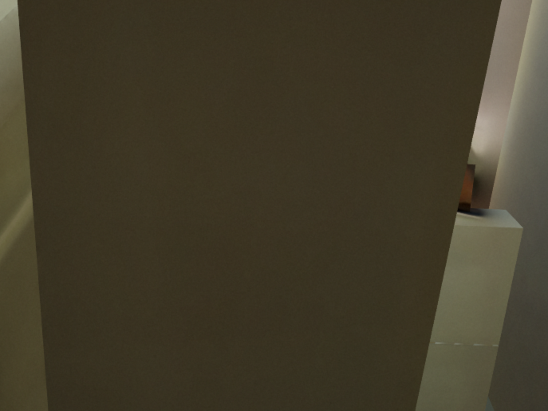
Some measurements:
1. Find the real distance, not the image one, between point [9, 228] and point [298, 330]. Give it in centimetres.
approximately 9 cm
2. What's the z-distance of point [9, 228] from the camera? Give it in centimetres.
approximately 11 cm
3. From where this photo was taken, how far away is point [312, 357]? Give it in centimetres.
approximately 3 cm
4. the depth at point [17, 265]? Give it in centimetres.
approximately 11 cm
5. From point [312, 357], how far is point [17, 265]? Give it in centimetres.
approximately 9 cm
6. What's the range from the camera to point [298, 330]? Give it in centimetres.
approximately 3 cm
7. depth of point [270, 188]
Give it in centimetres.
approximately 3 cm
